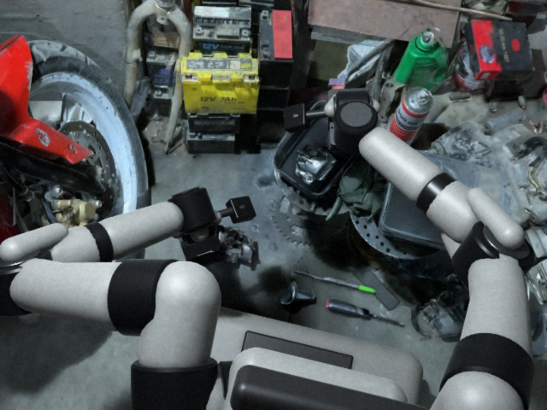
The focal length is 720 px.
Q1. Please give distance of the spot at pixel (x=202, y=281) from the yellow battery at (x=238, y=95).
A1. It's about 0.71 m.

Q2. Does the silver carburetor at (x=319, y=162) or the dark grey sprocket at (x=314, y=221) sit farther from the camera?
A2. The dark grey sprocket is farther.

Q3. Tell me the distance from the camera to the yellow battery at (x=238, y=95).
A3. Close to 1.43 m.

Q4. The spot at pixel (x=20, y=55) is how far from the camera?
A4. 1.21 m.

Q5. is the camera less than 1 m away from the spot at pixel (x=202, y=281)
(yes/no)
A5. Yes.

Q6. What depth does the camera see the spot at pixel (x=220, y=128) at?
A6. I'd say 1.54 m.

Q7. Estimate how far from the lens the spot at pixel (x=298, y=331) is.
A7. 1.32 m, roughly.

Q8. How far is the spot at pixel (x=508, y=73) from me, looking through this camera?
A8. I'd say 1.59 m.

